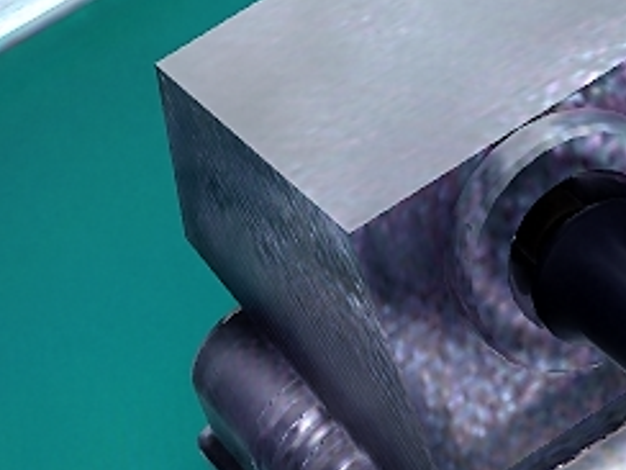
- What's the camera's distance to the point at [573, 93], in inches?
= 17.4
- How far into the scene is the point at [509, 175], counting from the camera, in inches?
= 17.1
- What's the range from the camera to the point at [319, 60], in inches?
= 18.7
